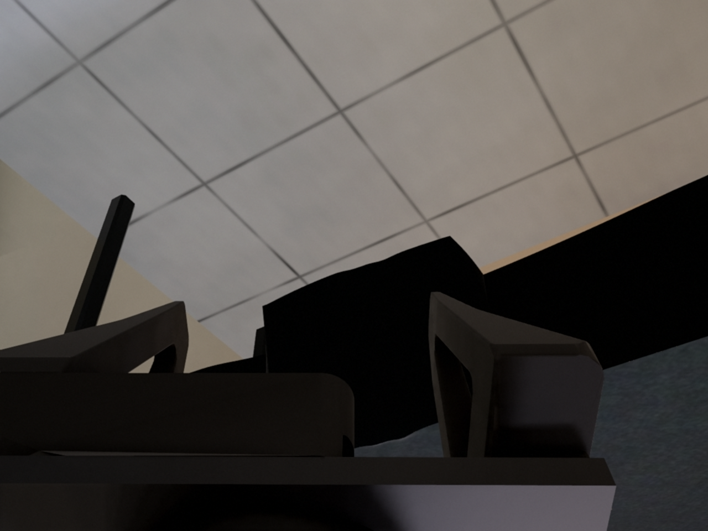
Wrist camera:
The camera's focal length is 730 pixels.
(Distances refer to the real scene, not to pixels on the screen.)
Between the spot at pixel 704,324 and the spot at pixel 332,481, the distance is 45cm.
Between the spot at pixel 329,355 and the spot at pixel 147,529, the distance is 52cm.
Between the spot at pixel 474,294 and the spot at pixel 72,505, the distance is 53cm.
The camera sees the spot at pixel 332,481 at a depth of 11cm.
The distance between the lens and the spot at pixel 329,355 is 63cm.
Out of the spot at pixel 147,529 and the spot at pixel 704,324, the one further from the camera is the spot at pixel 704,324.
